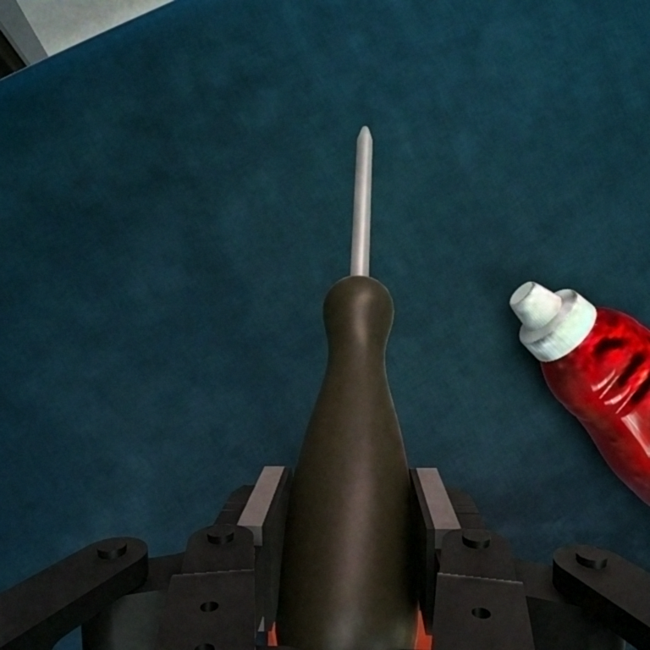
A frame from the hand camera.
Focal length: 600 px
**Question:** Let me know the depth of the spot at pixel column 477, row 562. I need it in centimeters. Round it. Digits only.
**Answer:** 10

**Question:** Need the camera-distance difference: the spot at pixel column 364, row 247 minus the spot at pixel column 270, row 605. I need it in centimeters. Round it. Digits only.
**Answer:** 7

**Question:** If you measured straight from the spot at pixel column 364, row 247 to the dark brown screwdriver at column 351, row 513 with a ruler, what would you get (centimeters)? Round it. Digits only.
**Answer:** 9

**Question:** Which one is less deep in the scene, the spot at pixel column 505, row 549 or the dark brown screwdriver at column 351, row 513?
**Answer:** spot at pixel column 505, row 549

